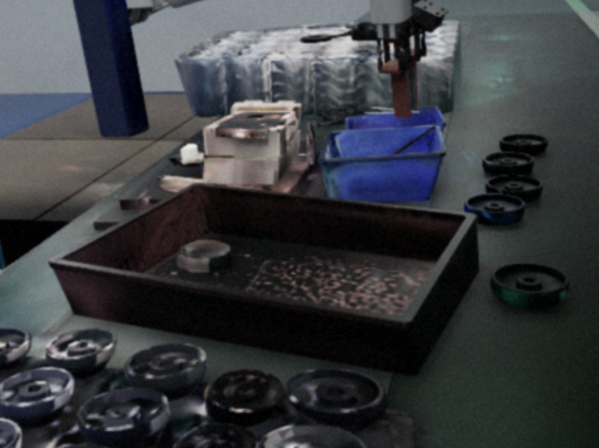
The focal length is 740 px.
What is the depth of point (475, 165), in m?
1.01
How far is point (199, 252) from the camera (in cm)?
73.0
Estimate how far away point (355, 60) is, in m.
1.31
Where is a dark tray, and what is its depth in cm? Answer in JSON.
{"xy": [373, 233], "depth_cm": 73.5}
